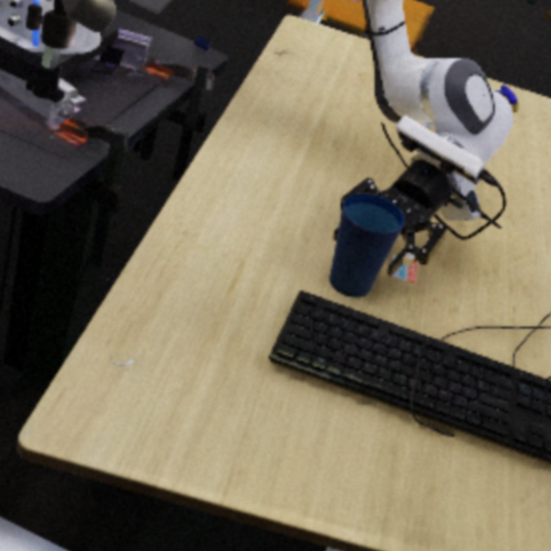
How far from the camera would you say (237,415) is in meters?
0.999

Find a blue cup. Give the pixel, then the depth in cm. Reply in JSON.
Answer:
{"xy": [371, 235], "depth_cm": 110.3}

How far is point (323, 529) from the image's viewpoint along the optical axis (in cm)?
91.1

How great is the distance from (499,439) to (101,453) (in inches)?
17.18

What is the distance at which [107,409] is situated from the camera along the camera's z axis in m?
0.972

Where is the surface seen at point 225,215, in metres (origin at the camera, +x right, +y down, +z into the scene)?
(-0.070, -0.086, 1.268)

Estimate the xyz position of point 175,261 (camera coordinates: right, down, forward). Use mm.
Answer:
(-127, -20, 1171)

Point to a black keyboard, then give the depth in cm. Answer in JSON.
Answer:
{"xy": [379, 361], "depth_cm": 107.0}

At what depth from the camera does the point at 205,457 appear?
3.115ft

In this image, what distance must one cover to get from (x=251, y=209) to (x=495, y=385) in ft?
1.440

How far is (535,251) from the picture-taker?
1.366 meters

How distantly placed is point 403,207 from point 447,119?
0.147 m

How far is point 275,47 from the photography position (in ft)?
5.674

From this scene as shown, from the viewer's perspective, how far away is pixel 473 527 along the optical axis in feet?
3.101

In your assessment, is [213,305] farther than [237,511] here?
Yes

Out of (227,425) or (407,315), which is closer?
(227,425)

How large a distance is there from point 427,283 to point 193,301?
0.340 meters

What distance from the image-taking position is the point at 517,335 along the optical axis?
1.198 meters

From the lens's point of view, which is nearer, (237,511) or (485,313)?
(237,511)
